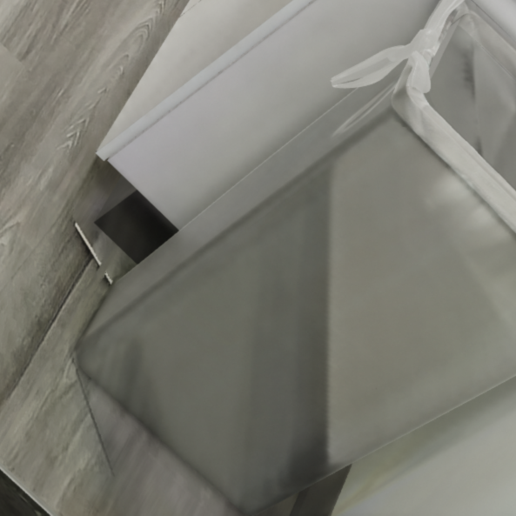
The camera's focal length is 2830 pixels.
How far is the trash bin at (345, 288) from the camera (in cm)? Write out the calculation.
True size ≈ 45.2 cm
Opposite edges: (269, 157), (474, 397)
Apparent size = √((474 − 269)² + (397 − 157)²) = 316 px
Distance from the camera = focal length × true size / apparent size = 2830 × 45.2 / 316 = 404.8 cm
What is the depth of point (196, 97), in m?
4.185
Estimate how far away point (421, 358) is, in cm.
400.0
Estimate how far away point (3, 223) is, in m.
4.222
